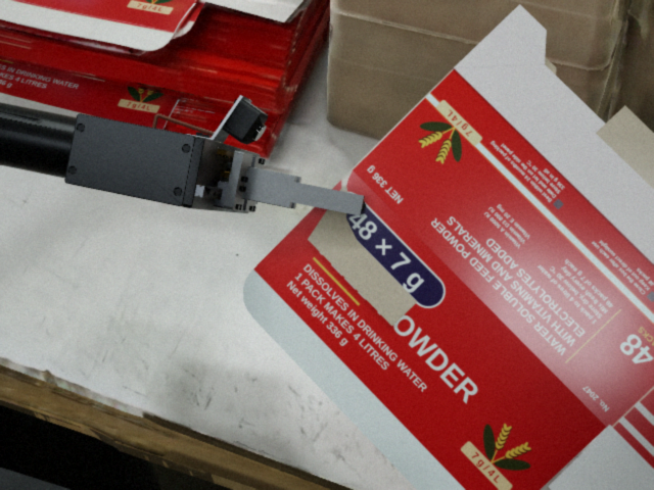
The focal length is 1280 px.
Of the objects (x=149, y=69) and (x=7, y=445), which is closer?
(x=149, y=69)

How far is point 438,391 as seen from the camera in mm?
822

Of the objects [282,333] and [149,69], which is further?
[149,69]

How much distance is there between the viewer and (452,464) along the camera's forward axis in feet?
2.69

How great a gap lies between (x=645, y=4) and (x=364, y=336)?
0.35 m

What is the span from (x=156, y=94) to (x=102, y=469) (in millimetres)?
450

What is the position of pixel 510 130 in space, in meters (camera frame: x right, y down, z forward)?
(0.117, -0.073, 0.819)

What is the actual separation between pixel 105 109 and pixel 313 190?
0.37m

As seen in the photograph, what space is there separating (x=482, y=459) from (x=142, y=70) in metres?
0.49

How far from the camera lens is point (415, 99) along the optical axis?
3.487 ft

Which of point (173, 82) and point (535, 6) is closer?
point (535, 6)

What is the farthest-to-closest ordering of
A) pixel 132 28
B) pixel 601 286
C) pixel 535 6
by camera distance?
pixel 132 28, pixel 535 6, pixel 601 286

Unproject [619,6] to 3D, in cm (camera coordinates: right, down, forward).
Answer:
(21.9, -17.8, 95.7)

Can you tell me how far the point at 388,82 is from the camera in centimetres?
106.0

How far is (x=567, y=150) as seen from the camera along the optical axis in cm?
81.3

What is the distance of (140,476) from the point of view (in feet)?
4.85

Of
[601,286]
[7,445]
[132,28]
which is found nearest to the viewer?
[601,286]

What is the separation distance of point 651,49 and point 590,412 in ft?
1.11

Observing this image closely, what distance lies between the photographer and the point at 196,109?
44.65 inches

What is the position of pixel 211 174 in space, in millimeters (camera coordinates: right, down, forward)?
(-72, -44, 801)

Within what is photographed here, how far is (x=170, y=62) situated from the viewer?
3.628 ft

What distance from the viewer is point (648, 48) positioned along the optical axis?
1005 millimetres

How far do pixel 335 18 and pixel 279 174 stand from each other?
0.801 ft
